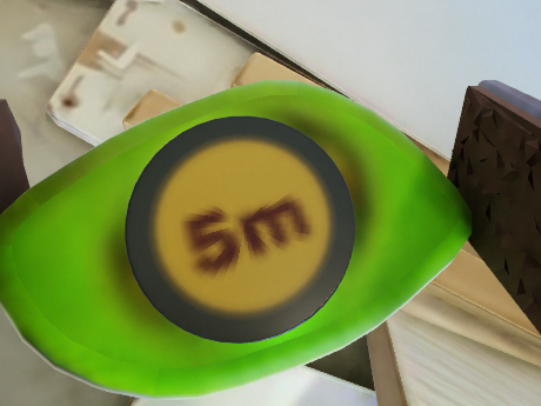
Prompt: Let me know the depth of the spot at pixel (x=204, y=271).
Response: The depth of the spot at pixel (x=204, y=271) is 0.068 meters.

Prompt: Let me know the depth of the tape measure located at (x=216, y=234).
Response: The tape measure located at (x=216, y=234) is at a depth of 0.069 meters.

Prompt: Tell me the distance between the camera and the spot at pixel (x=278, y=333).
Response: By my estimate, the spot at pixel (x=278, y=333) is 0.068 meters from the camera.

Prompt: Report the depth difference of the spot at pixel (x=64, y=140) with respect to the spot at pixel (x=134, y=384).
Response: From the viewpoint, the spot at pixel (x=64, y=140) is farther than the spot at pixel (x=134, y=384) by approximately 0.143 meters.

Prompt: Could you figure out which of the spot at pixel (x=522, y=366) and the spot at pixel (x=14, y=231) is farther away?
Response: Ranking the spot at pixel (x=522, y=366) and the spot at pixel (x=14, y=231) by depth, the farther comes out as the spot at pixel (x=522, y=366).

